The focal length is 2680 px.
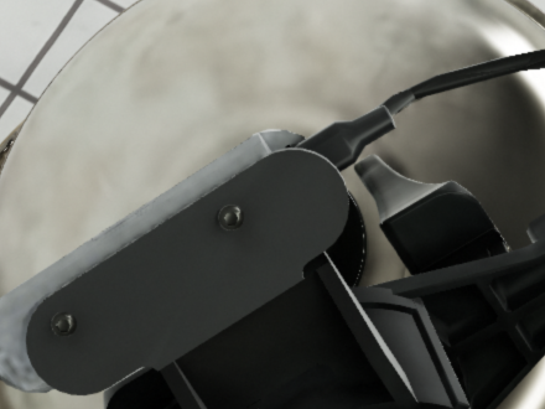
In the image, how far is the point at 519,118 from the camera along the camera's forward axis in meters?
0.772

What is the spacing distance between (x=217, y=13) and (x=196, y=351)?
0.217 metres

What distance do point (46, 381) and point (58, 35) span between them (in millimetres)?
423

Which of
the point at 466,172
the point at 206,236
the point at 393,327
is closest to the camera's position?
the point at 206,236

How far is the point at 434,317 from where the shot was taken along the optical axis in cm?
65.9

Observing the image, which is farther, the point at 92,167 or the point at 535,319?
the point at 92,167

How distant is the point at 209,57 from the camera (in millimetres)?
794

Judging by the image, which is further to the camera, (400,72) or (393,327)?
(400,72)

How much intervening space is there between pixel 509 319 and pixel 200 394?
91 mm

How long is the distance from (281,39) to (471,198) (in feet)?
0.459

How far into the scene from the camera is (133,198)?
2.584ft

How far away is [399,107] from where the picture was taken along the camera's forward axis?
1.977ft

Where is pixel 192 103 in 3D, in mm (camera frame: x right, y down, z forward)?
(-24, -30, 790)

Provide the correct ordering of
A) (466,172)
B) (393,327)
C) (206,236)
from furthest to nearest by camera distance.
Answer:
1. (466,172)
2. (393,327)
3. (206,236)

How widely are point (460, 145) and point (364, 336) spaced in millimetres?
180

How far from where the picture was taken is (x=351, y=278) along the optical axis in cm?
75.9

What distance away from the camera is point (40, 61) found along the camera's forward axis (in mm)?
1007

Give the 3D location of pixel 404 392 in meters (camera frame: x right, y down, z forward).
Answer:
(0.030, 0.042, 0.604)

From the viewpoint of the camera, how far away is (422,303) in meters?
0.652

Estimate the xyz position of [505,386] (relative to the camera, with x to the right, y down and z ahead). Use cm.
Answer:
(5.8, 4.5, 66.7)

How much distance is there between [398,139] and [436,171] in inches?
0.59

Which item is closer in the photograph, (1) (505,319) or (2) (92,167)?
(1) (505,319)

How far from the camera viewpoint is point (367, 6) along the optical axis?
79.0 centimetres
